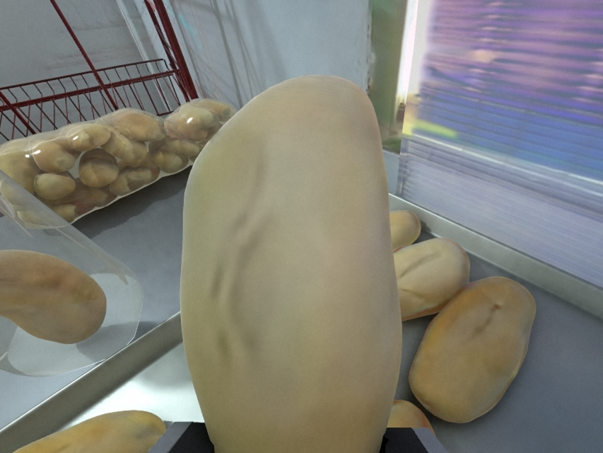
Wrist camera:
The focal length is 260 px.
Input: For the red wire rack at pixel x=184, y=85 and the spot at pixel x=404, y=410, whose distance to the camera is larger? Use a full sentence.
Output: Between the spot at pixel x=404, y=410 and the red wire rack at pixel x=184, y=85, the one that lies farther from the camera is the red wire rack at pixel x=184, y=85.
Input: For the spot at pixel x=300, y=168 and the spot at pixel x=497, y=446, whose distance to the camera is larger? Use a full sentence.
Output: Between the spot at pixel x=497, y=446 and the spot at pixel x=300, y=168, the one that lies farther from the camera is the spot at pixel x=497, y=446.
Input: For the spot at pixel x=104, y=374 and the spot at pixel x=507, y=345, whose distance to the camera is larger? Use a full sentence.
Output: Between the spot at pixel x=507, y=345 and the spot at pixel x=104, y=374, the one that lies farther from the camera is the spot at pixel x=104, y=374.
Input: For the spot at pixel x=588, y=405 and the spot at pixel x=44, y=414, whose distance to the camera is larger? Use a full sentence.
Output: Between the spot at pixel x=44, y=414 and the spot at pixel x=588, y=405, the one that lies farther from the camera is the spot at pixel x=44, y=414.
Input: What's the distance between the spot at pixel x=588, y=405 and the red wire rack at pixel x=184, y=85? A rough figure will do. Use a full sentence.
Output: The straight-line distance between the spot at pixel x=588, y=405 and the red wire rack at pixel x=184, y=85 is 0.86 metres.
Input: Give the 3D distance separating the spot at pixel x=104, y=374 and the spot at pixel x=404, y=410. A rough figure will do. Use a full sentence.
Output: In the real scene, the spot at pixel x=104, y=374 and the spot at pixel x=404, y=410 are separated by 0.26 metres, point to point.
